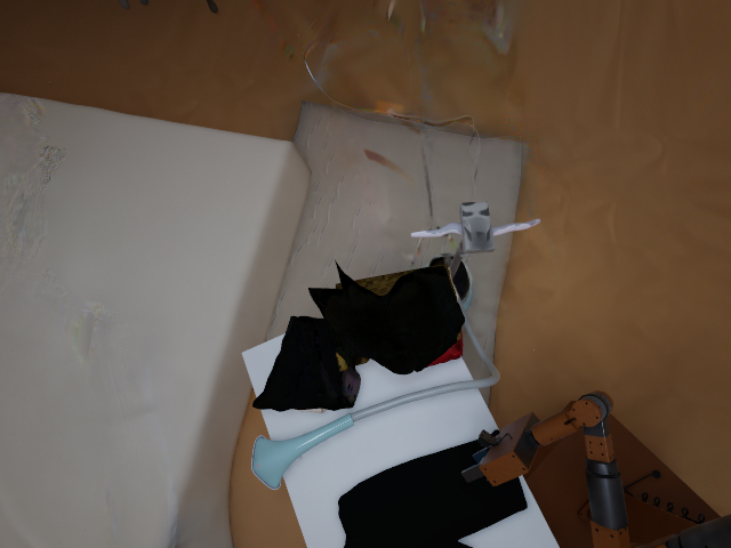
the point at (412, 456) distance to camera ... 106.0 centimeters
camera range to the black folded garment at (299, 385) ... 104.1 centimeters
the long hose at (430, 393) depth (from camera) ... 106.9 centimeters
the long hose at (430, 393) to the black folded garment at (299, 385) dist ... 36.1 centimeters
